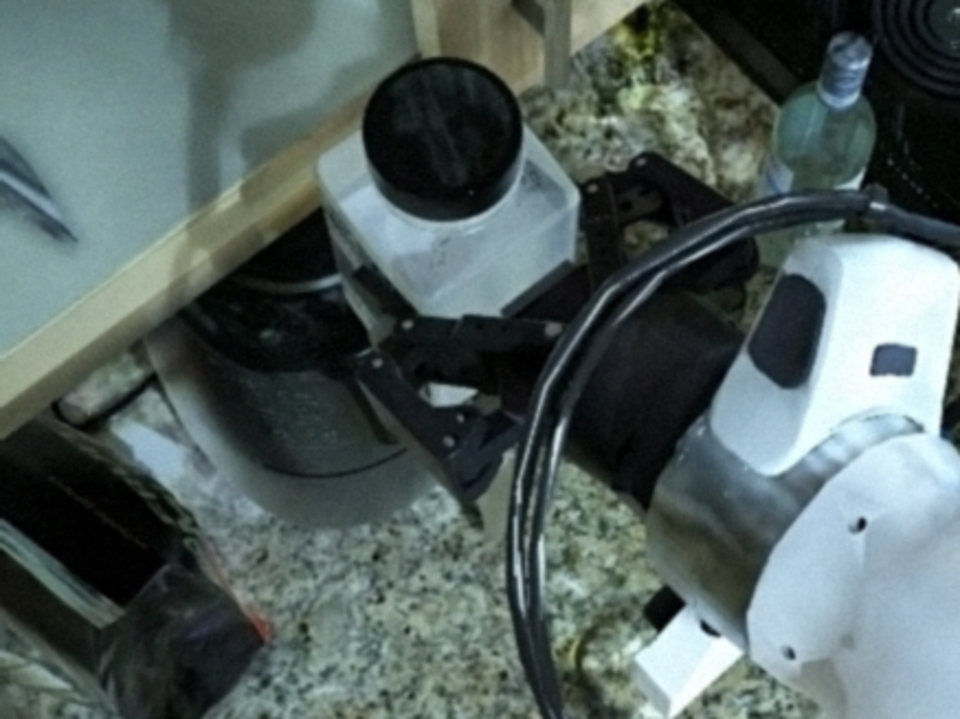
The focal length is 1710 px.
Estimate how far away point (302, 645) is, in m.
1.319
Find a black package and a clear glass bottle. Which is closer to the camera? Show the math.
Black package: at (64, 585), depth ≈ 100.9 cm
Clear glass bottle: at (831, 139), depth ≈ 123.7 cm
Depths: 100.9 < 123.7
Answer: black package
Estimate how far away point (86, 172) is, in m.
0.744
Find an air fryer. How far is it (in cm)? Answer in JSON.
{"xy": [407, 487], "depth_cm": 126.8}
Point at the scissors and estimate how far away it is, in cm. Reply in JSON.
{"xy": [27, 192], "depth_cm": 73.3}
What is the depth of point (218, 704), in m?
1.302
